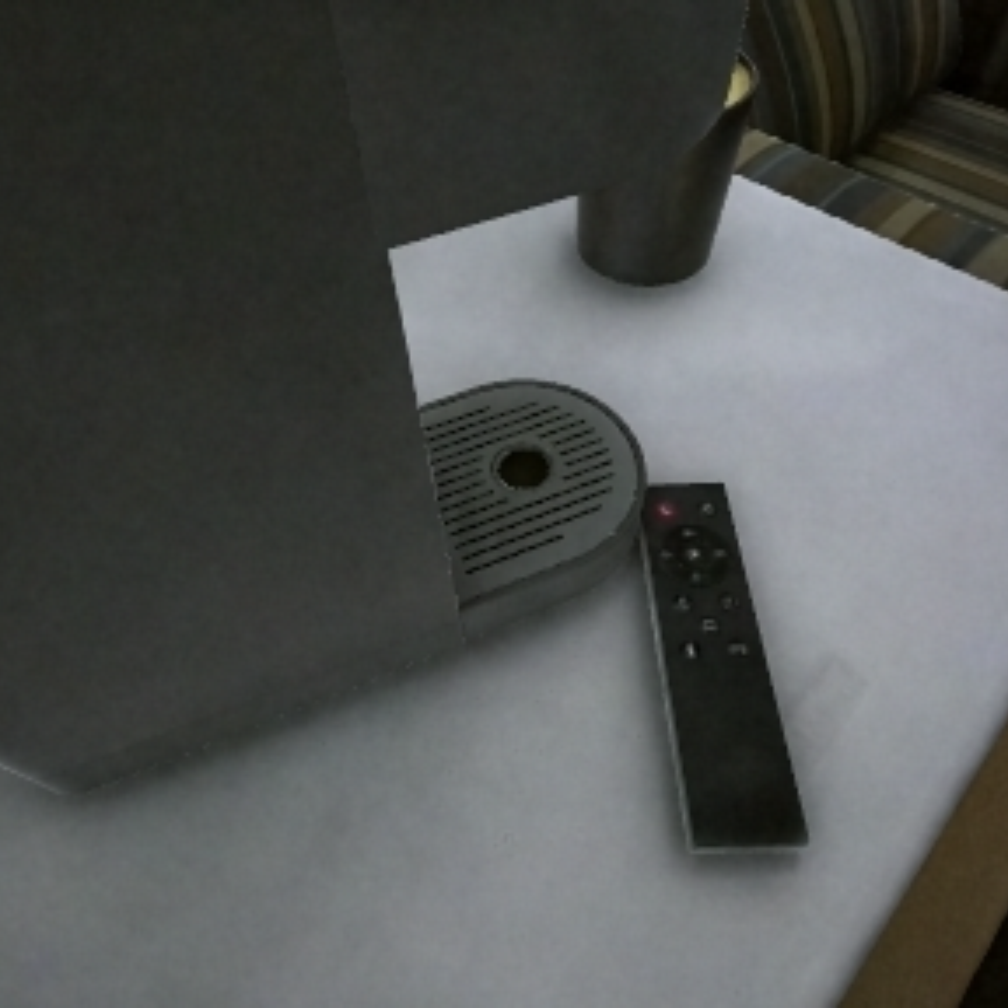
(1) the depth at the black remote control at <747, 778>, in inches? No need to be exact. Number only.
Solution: 10
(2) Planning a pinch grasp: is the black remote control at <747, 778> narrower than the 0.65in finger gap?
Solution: no
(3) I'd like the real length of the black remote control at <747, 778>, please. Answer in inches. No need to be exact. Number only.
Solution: 6
